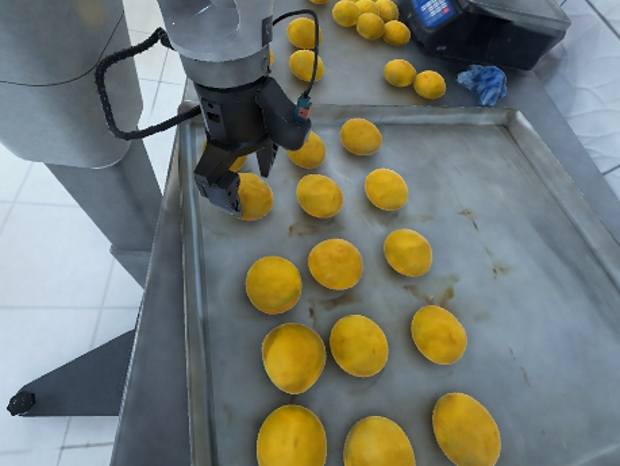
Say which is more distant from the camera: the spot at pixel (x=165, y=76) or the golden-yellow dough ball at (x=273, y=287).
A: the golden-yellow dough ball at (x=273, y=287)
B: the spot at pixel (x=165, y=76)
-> B
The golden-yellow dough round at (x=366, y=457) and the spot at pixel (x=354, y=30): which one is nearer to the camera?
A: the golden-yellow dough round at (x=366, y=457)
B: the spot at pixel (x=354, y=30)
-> A
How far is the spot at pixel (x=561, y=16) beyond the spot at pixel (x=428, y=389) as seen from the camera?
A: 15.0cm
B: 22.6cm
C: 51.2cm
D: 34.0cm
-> D
